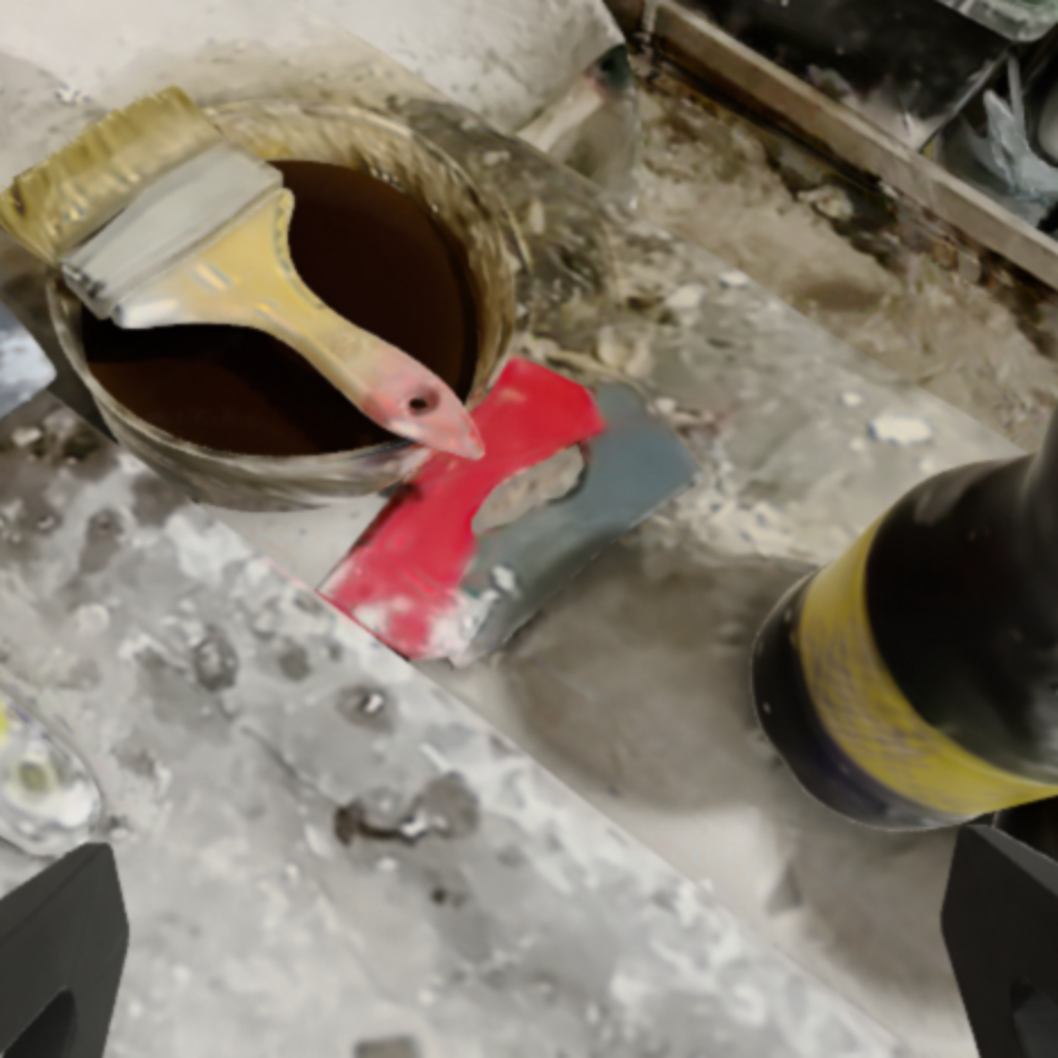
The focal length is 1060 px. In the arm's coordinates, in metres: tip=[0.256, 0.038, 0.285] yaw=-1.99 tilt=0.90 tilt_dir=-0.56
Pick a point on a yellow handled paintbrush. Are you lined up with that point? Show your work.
Yellow handled paintbrush: pixel (137, 263)
Spot straight below the gripper: (376, 980)
Gap right in the image ≈ -0.100 m
Gap up in the image ≈ 0.238 m
Image right, in the arm's axes = (cos(yaw), sin(yaw)) = (cos(-1.99), sin(-1.99)) = (-0.407, -0.913)
Image up, in the arm's axes = (-sin(yaw), cos(yaw)) = (0.913, -0.407)
Move = gap right × image right + gap up × image up = -0.100 × (-0.407, -0.913) + 0.238 × (0.913, -0.407) = (0.258, -0.006) m
Target = tip + move = (0.256, 0.038) + (0.258, -0.006) = (0.514, 0.032) m
Length of the move = √(0.258² + (-0.006)²) = 0.258 m
Lined up (within 0.02 m)? 0.258 ≥ 0.02, so no
